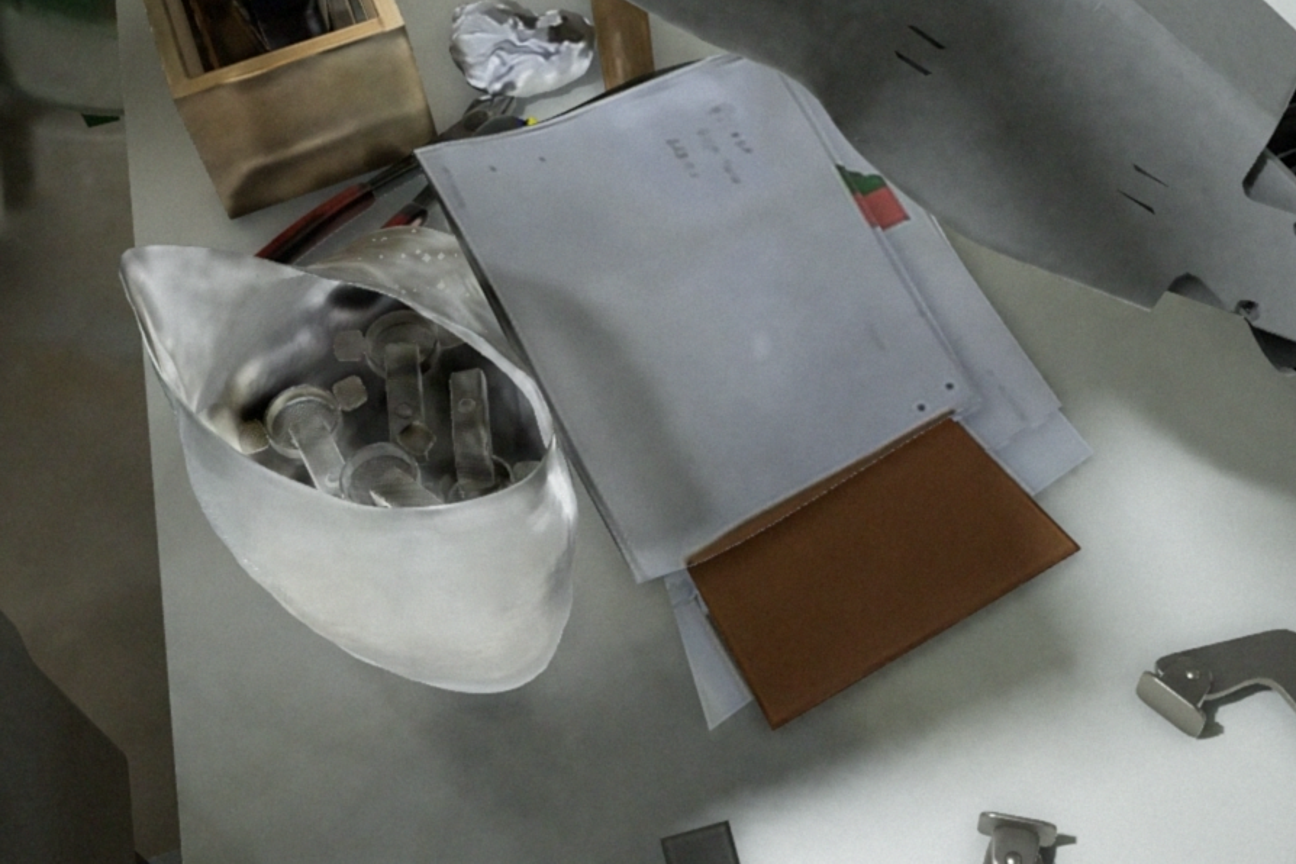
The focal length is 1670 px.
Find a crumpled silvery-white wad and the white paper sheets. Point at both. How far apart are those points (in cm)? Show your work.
Crumpled silvery-white wad: pixel (538, 50), depth ~ 85.2 cm
White paper sheets: pixel (632, 234), depth ~ 75.3 cm
Gap across the image ~ 11.2 cm
Depth gap = 85.2 - 75.3 = 9.9 cm
Straight-line distance = sqrt(gap across the image**2 + depth gap**2) = sqrt(11.2**2 + 9.9**2) = 14.9 cm
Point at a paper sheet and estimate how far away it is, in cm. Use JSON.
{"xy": [712, 654], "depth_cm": 68.0}
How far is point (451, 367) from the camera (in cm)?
77.0
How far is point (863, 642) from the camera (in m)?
0.677
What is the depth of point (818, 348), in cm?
74.3
